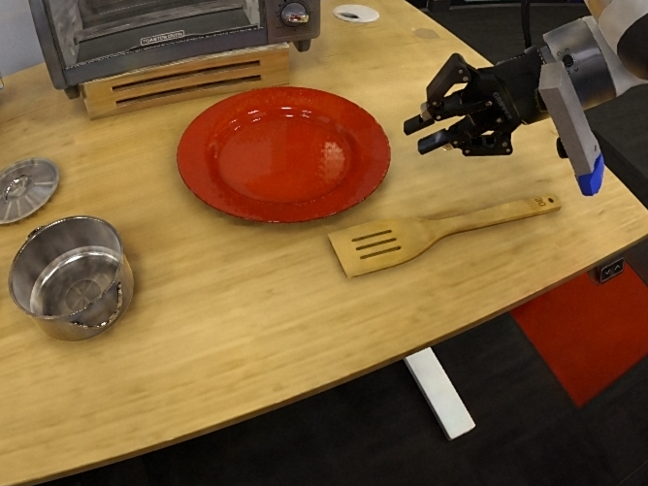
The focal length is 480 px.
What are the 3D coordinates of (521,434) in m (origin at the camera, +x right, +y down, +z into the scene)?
(0.534, 0.504, 1.146)

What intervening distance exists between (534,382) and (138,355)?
3.862 ft

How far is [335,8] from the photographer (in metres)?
0.89

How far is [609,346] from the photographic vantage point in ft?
4.33

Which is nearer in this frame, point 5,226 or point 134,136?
point 5,226

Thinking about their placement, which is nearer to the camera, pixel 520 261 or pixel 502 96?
pixel 502 96

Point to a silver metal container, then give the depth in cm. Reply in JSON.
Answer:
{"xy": [59, 264], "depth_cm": 46.3}

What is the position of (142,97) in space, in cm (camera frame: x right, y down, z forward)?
(-27.2, -22.2, 66.9)

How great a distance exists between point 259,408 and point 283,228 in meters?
0.20

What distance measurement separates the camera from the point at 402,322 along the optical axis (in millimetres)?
446

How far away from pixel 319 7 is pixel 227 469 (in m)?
1.02

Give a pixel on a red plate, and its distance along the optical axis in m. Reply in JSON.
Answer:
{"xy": [348, 158], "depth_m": 0.589}

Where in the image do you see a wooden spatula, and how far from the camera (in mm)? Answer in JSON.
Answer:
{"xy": [408, 239], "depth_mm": 500}

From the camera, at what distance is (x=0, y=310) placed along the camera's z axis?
424mm

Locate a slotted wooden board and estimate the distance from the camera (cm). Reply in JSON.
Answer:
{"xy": [278, 67], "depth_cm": 66.7}

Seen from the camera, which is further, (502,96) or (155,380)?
(502,96)

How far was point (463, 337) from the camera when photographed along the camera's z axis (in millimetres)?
1340

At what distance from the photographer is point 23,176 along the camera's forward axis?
532mm

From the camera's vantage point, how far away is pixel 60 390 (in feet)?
1.24

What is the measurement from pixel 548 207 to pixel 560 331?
988mm

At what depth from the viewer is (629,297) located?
144.7 cm
